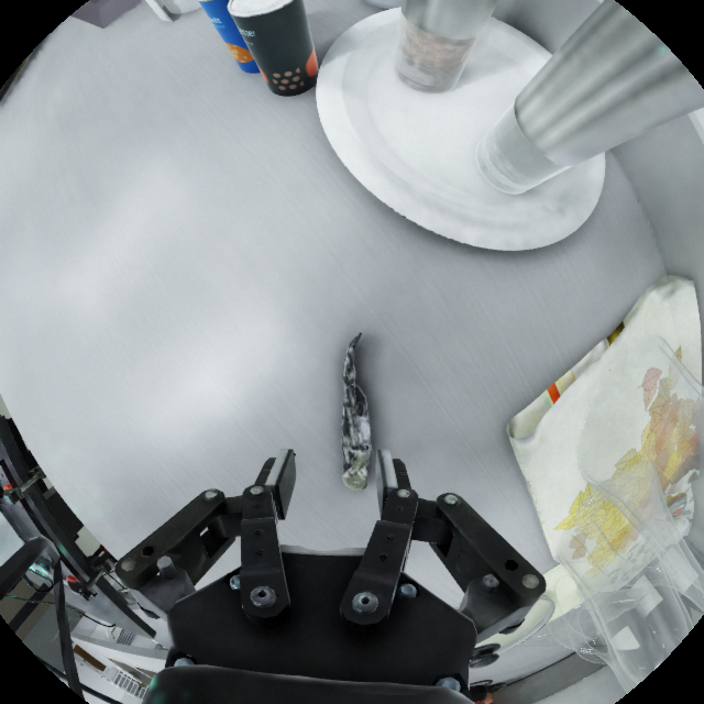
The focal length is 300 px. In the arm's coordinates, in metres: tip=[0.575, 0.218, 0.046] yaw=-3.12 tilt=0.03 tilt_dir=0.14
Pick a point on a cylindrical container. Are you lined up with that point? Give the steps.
Cylindrical container: at (422, 70)
Spot straight below the gripper: (341, 420)
Offset right in the picture ≈ 0.055 m
Offset up in the picture ≈ 0.241 m
Picture right, in the arm's axes = (cos(yaw), sin(yaw)) = (cos(-3.12), sin(-3.12)) = (-1.000, -0.022)
Picture up, in the arm's axes = (-sin(yaw), cos(yaw)) = (0.022, -1.000)
Move = offset right × picture right + offset up × picture up = 0.055 × (-1.000, -0.022) + 0.241 × (0.022, -1.000) = (-0.050, -0.242) m
Target = tip + move = (0.575, 0.218) + (-0.050, -0.242) = (0.525, -0.024) m
Distance to move = √((-0.050)² + (-0.242)²) = 0.247 m
Lined up (within 0.02 m)? 0.247 ≥ 0.02, so no
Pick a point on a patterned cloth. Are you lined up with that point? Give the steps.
Patterned cloth: at (558, 493)
Spot straight below the gripper: (341, 420)
Offset right in the picture ≈ 0.202 m
Offset up in the picture ≈ -0.085 m
Picture right, in the arm's axes = (cos(yaw), sin(yaw)) = (cos(-3.12), sin(-3.12)) = (-1.000, -0.022)
Picture up, in the arm's axes = (-sin(yaw), cos(yaw)) = (0.022, -1.000)
Move = offset right × picture right + offset up × picture up = 0.202 × (-1.000, -0.022) + (-0.085) × (0.022, -1.000) = (-0.204, 0.081) m
Target = tip + move = (0.575, 0.218) + (-0.204, 0.081) = (0.371, 0.299) m
Distance to move = √((-0.204)² + 0.081²) = 0.219 m
Lined up (within 0.02 m)? 0.219 ≥ 0.02, so no
